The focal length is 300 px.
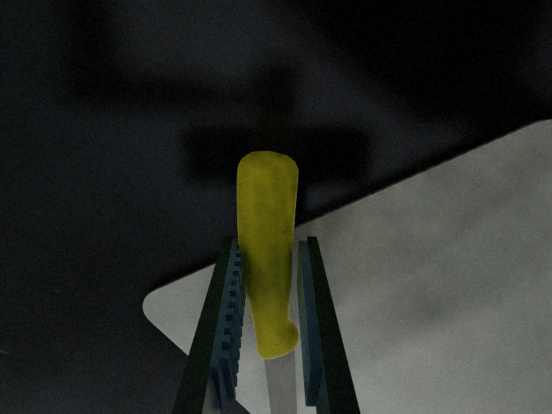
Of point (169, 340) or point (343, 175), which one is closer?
point (343, 175)

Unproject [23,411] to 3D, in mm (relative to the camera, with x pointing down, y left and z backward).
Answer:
(148, 183, -216)

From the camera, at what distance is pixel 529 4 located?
9.5 centimetres

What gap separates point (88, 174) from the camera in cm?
12.5

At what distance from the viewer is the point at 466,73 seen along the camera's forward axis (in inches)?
4.13

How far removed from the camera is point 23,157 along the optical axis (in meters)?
0.122

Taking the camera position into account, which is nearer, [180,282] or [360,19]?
[360,19]

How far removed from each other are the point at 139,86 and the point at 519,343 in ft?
0.757

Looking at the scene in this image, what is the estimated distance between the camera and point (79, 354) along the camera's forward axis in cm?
18.4

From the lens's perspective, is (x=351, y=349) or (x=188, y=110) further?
(x=351, y=349)

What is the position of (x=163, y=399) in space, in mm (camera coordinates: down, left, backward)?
(134, 78, -207)

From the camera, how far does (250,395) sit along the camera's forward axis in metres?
0.197

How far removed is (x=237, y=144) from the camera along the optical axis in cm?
11.8

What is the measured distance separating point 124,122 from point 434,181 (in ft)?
0.406

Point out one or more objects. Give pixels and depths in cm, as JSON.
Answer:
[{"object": "knife", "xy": [272, 270], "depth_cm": 10.4}]

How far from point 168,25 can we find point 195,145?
1.61 inches

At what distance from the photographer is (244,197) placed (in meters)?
0.094

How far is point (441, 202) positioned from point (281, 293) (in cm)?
7.6
